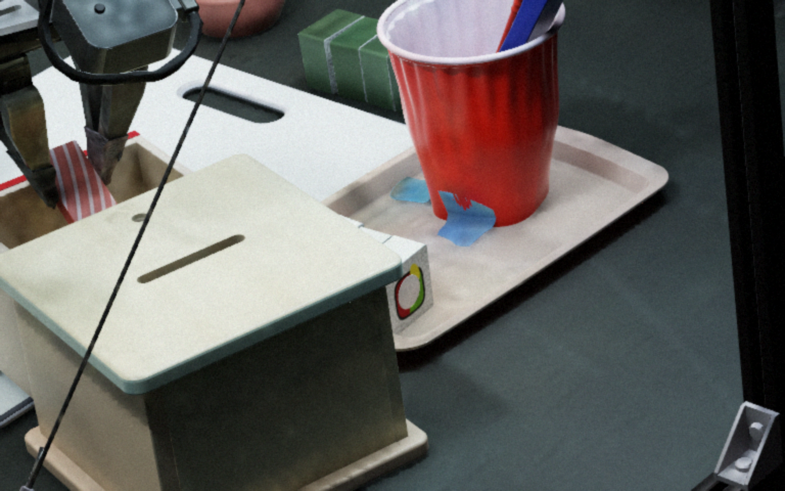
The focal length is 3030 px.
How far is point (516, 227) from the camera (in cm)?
164.8
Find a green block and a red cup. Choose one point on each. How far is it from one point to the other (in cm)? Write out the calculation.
Green block: at (353, 40), depth ~ 179.1 cm
Red cup: at (492, 165), depth ~ 162.4 cm
Difference across the image ~ 11.0 cm
Depth difference = 179.1 - 162.4 = 16.7 cm
Straight-line distance = sqrt(difference across the image**2 + depth difference**2) = sqrt(11.0**2 + 16.7**2) = 20.0 cm
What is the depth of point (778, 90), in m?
1.325
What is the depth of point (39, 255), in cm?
147.1
